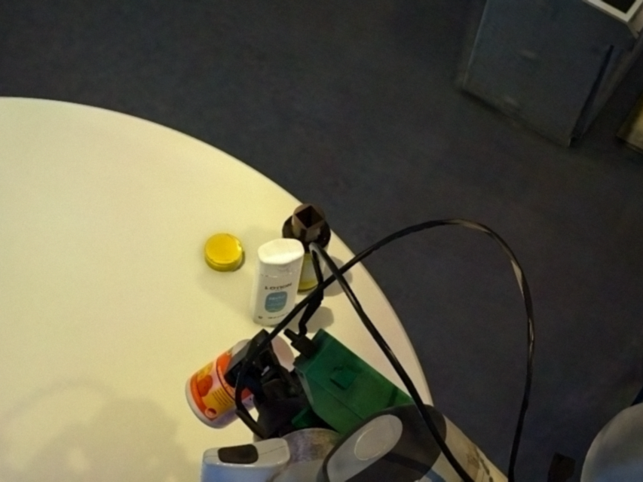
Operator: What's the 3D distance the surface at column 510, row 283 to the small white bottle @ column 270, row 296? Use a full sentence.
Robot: Between the surface at column 510, row 283 and the small white bottle @ column 270, row 296, the distance is 146 cm.
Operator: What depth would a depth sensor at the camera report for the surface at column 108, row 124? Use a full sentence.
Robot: Seen from the camera, the surface at column 108, row 124 lies at a depth of 204 cm.
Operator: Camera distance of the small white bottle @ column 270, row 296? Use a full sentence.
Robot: The depth of the small white bottle @ column 270, row 296 is 187 cm.
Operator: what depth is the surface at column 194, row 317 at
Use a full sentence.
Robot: The distance from the camera to the surface at column 194, row 317 is 191 cm.
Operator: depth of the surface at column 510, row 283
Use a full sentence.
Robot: The surface at column 510, row 283 is at a depth of 328 cm.
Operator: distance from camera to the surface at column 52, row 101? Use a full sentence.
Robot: The estimated depth of the surface at column 52, row 101 from the camera is 205 cm.
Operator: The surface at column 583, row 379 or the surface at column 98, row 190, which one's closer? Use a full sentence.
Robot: Between the surface at column 98, row 190 and the surface at column 583, row 379, the one that comes first in depth is the surface at column 98, row 190.
